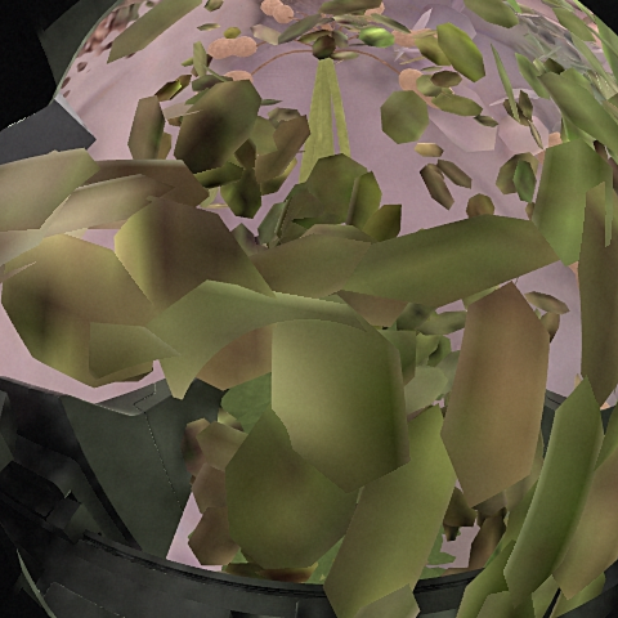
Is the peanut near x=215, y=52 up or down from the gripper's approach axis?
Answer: Move the gripper up.
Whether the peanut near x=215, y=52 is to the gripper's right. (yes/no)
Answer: No.
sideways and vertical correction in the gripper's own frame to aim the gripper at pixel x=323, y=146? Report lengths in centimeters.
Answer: It's 1.1 cm left and 8.6 cm up in the gripper's frame.
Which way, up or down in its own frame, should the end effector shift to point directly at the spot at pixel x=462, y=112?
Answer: For pointing at the spot at pixel x=462, y=112, the required vertical shift in the gripper frame is up.
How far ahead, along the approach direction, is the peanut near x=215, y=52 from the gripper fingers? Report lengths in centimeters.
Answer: Estimated 8.0 cm.
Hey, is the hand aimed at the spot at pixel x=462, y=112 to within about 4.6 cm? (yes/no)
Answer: No.
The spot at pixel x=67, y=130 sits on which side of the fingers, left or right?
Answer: Confirmed: left.
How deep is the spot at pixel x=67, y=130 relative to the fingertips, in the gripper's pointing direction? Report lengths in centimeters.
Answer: Around 4.9 cm to go.
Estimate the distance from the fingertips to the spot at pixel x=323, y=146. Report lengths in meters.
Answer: That's about 0.095 m.
